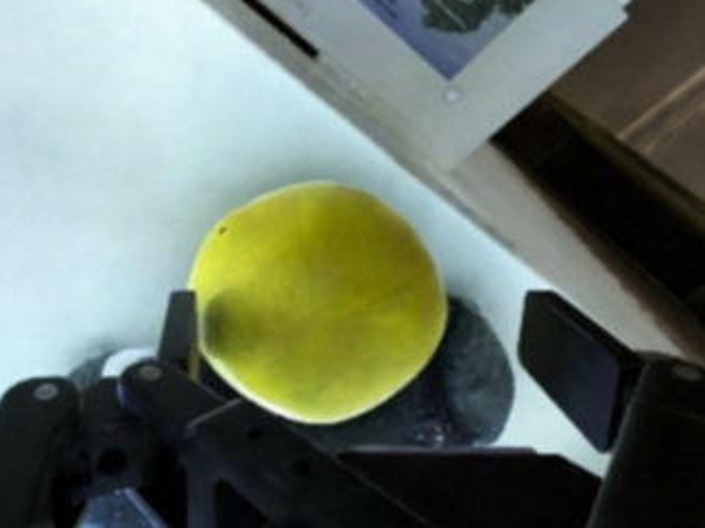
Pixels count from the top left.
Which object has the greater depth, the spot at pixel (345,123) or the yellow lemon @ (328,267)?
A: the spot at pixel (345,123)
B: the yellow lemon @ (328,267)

A: the spot at pixel (345,123)

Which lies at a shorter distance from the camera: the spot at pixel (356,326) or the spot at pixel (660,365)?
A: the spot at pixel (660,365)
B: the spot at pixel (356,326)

A: the spot at pixel (660,365)

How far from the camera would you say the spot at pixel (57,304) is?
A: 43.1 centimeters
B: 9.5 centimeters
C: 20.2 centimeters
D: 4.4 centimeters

C: 20.2 centimeters

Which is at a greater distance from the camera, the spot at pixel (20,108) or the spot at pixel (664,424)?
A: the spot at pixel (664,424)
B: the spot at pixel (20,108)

B: the spot at pixel (20,108)

